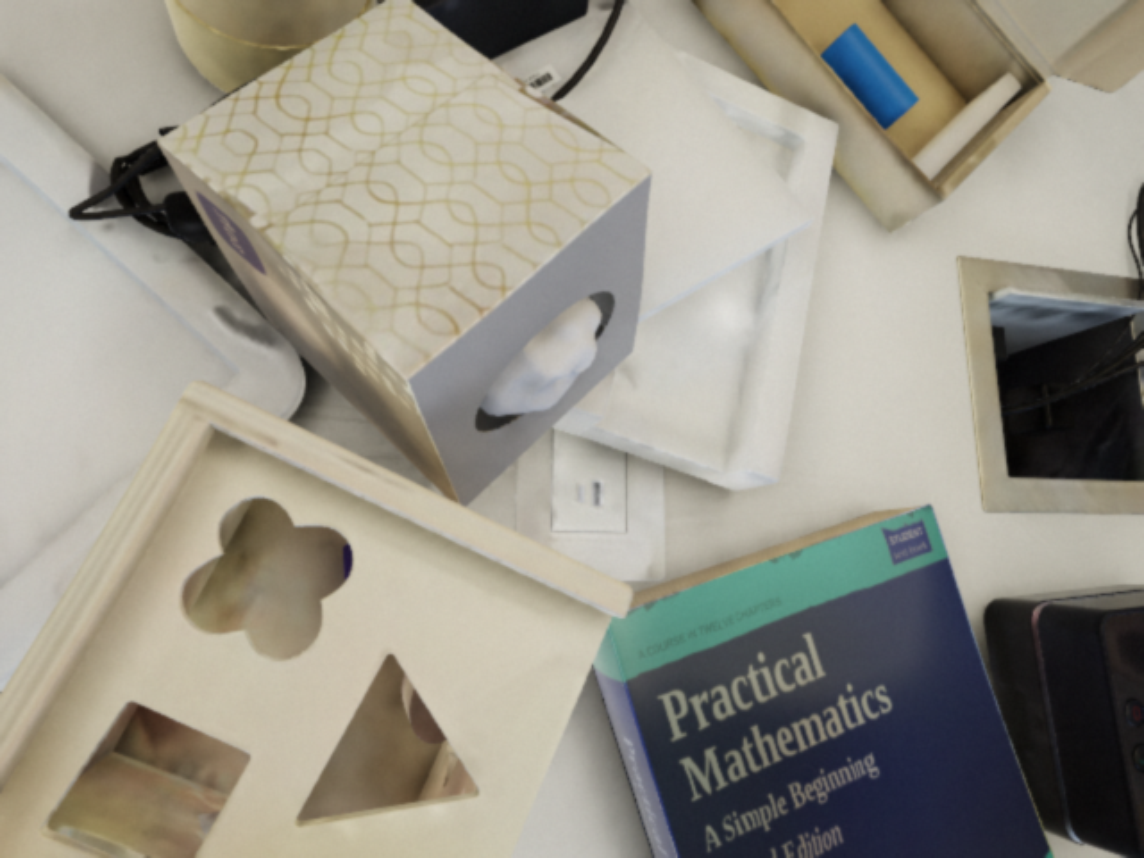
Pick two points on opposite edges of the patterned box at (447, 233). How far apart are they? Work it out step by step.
True size ≈ 16.5 cm
Edges: (279, 65), (597, 384)
Apparent size = √((597 − 279)² + (384 − 65)²) = 450 px
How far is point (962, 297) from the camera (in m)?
0.462
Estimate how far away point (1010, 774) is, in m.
0.362
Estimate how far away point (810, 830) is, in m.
0.331
